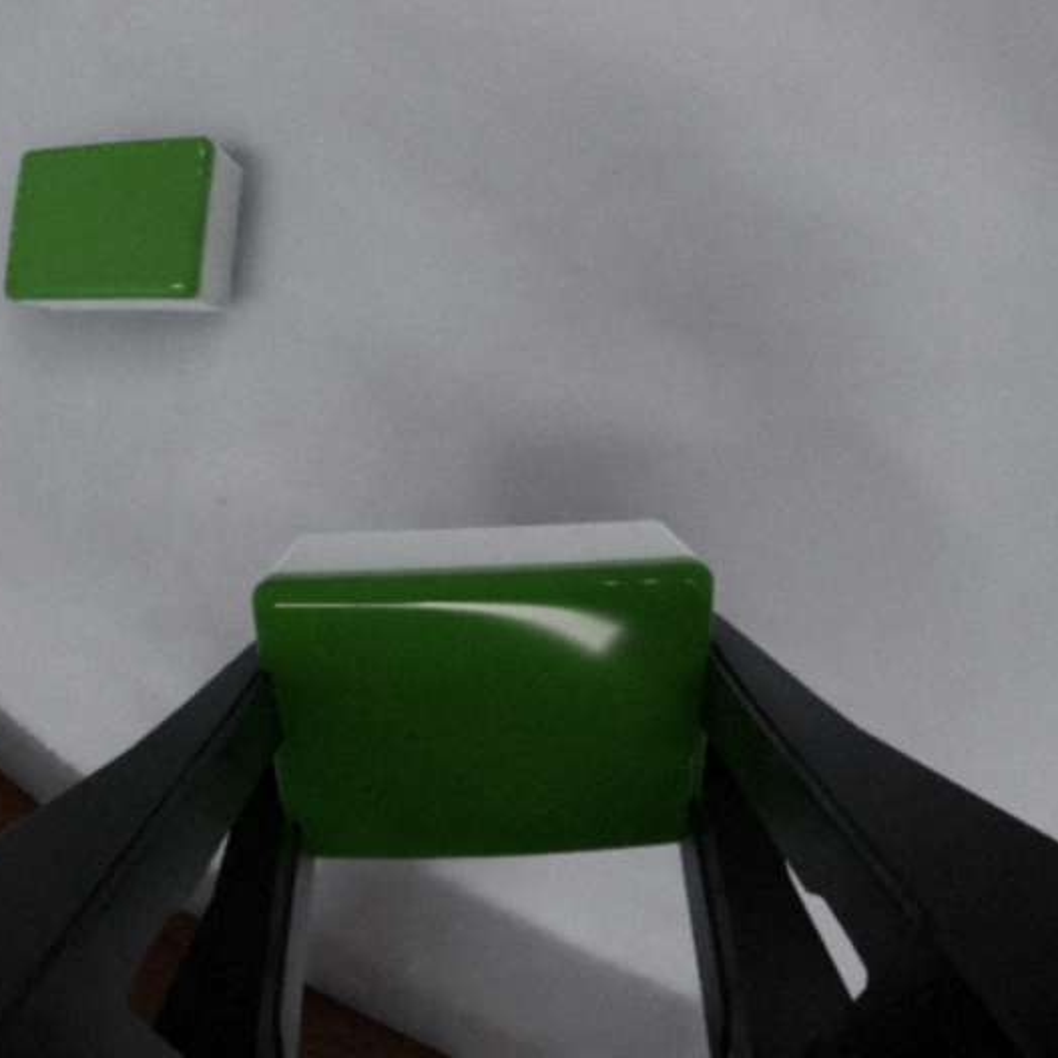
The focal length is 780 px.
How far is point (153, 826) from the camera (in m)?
0.053
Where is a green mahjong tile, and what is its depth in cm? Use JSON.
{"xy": [583, 725], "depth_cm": 8.5}
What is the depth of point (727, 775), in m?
0.088
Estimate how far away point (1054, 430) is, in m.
0.181
